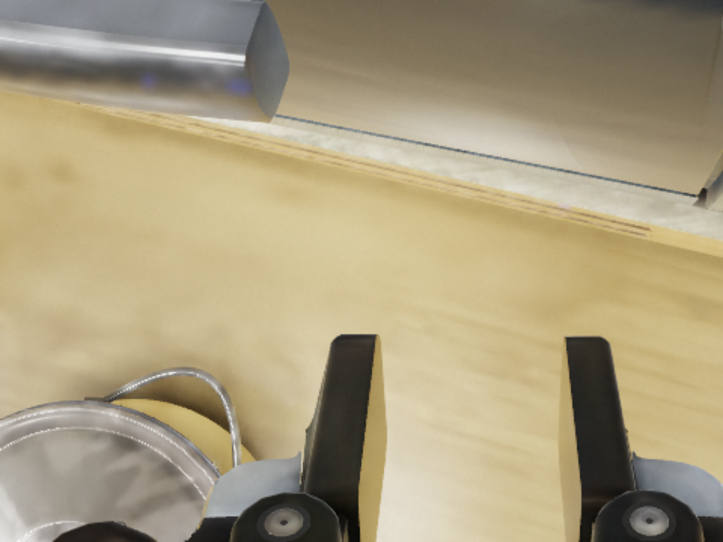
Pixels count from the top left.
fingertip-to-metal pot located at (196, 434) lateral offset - 3.8in to the left.
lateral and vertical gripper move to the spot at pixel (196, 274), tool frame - 4.2in to the left / 4.4in down.
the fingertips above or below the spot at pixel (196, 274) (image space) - Below.
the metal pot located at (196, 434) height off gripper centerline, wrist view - 5.6in down.
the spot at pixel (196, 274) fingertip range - 10.9in.
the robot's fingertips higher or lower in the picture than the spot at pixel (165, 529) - Higher.
